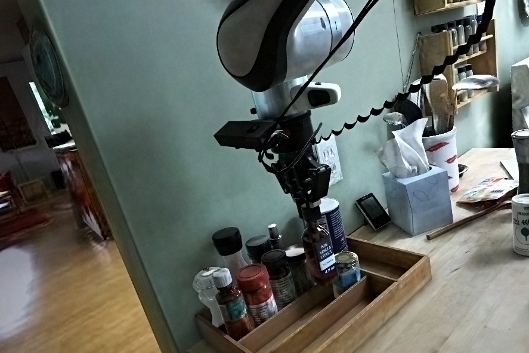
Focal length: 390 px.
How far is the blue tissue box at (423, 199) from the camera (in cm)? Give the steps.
Physical size ≈ 15.3 cm
Edge pixels: (387, 206), (450, 195)
Apparent size = √((450 − 387)² + (206 − 195)²) = 64 px
Depth = focal length × physical size ÷ apparent size = 390 × 15.3 ÷ 64 = 93.2 cm
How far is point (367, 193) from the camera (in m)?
1.039
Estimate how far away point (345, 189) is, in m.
0.975
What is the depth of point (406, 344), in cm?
60.3
